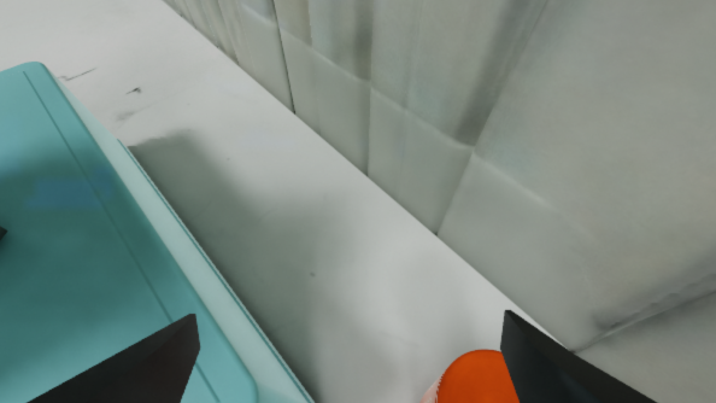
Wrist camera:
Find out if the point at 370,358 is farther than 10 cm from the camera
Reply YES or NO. YES
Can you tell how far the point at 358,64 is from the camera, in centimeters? ~23.3 cm
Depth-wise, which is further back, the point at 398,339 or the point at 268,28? the point at 268,28
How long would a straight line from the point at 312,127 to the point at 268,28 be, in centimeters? ~9.6 cm
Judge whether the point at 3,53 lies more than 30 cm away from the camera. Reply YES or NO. YES
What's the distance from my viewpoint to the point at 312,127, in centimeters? ~34.9 cm
